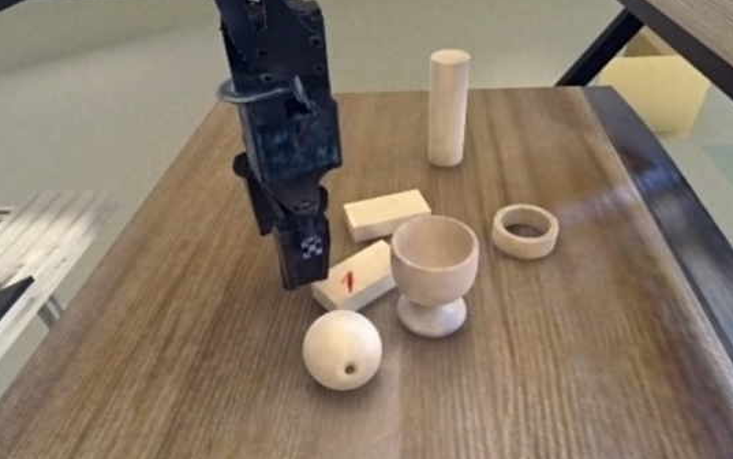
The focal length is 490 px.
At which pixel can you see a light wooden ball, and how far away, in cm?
(347,339), 24.4 cm

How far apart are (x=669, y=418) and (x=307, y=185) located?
0.700 feet

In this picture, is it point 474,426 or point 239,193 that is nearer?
point 474,426

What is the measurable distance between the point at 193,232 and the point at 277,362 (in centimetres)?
15.1

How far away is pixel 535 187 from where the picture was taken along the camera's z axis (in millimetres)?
400

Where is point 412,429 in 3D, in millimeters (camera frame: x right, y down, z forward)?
(23, 101, 248)

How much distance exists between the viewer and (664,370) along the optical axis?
10.51 inches

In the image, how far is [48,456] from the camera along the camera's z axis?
24.5 centimetres

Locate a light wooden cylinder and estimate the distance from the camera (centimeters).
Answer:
(455,99), 39.2 centimeters

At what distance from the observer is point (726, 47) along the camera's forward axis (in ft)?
0.837

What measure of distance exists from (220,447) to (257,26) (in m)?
0.203

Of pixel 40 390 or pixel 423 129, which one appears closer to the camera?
pixel 40 390

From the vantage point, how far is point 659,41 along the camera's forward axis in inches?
67.26

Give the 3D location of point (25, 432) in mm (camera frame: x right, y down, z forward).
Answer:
(-185, 110, 256)

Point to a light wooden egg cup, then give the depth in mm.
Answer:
[434, 288], 258 mm

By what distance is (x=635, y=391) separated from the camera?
25.9 centimetres

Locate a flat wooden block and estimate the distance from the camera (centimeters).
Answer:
(371,215), 36.1 centimeters

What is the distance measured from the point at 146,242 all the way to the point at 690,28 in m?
0.383

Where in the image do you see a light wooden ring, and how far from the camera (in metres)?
(546,220), 0.348 metres

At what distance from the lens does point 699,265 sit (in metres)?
0.317

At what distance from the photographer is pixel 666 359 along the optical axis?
0.272m

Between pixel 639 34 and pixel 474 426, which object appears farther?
pixel 639 34
